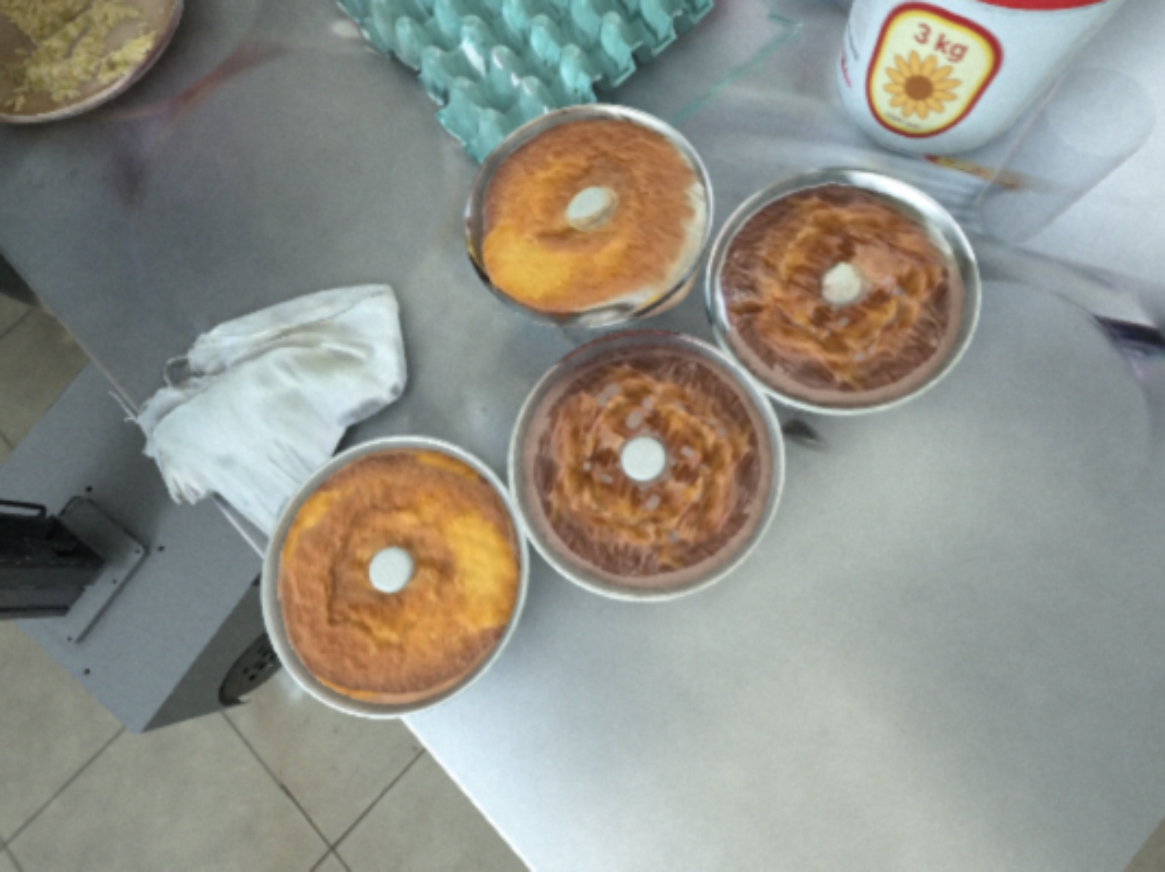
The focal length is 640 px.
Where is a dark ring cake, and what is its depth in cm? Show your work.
Pixel: (669, 390)
Edges: (522, 466), (773, 466)
Span in pixels = 773 − 522 = 251 px
Physical span ≈ 18.0 cm
Distance = focal length × physical span / span in pixels = 640 × 18.0 / 251 = 45.9 cm
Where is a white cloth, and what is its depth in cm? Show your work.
Pixel: (276, 436)
Edges: (163, 480), (401, 333)
Span in pixels = √((401 − 163)² + (480 − 333)²) = 280 px
Physical span ≈ 23.8 cm
Distance = focal length × physical span / span in pixels = 640 × 23.8 / 280 = 54.4 cm
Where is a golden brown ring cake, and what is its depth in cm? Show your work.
Pixel: (523, 213)
Edges: (483, 222), (705, 222)
Span in pixels = 705 − 483 = 222 px
Physical span ≈ 17.7 cm
Distance = focal length × physical span / span in pixels = 640 × 17.7 / 222 = 51.0 cm
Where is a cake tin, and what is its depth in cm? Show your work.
Pixel: (538, 387)
Edges: (550, 369), (742, 561)
Span in pixels = √((742 − 550)² + (561 − 369)²) = 272 px
Physical span ≈ 19.7 cm
Distance = focal length × physical span / span in pixels = 640 × 19.7 / 272 = 46.4 cm
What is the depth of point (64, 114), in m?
0.65
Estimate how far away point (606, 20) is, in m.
0.58
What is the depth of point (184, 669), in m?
1.04
